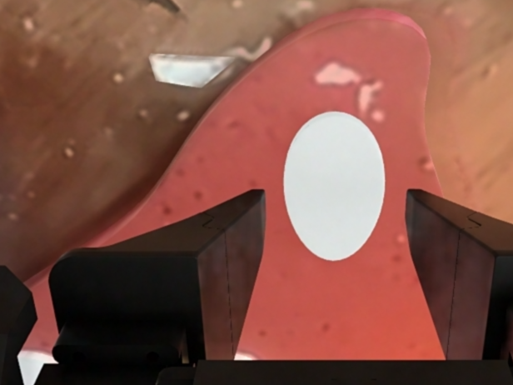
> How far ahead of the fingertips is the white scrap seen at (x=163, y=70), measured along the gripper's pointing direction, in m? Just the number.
0.024
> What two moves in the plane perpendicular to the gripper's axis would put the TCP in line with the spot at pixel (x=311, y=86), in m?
0.007 left and 0.031 up
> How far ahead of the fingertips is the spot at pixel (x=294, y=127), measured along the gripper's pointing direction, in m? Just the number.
0.014
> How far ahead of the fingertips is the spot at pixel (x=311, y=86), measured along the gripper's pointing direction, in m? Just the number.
0.014
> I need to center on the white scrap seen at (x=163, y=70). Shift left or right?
left
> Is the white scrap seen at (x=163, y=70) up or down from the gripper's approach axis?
up
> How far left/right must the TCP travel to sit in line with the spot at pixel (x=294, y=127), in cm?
1.2 left
